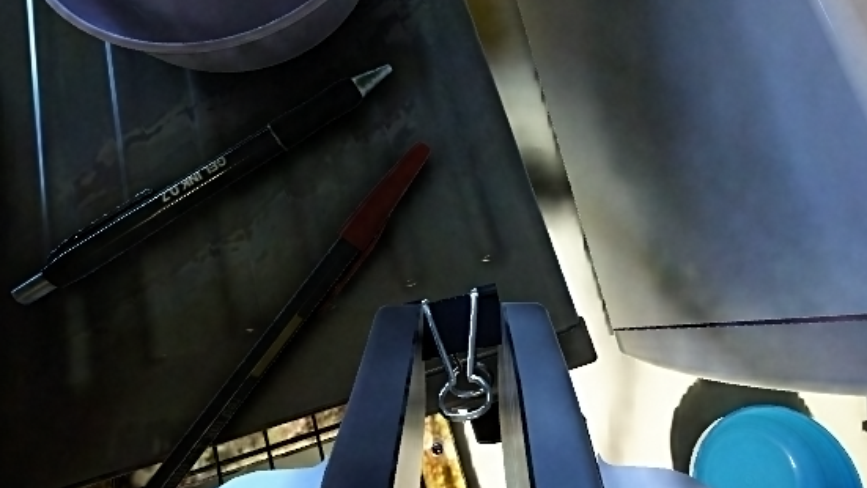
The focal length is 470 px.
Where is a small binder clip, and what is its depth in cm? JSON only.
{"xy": [444, 329], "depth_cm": 7.1}
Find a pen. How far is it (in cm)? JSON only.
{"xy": [117, 235], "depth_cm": 15.6}
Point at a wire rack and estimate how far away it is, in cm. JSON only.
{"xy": [295, 439], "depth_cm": 25.1}
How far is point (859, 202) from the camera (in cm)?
13.2
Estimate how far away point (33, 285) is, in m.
0.153
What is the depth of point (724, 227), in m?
0.197
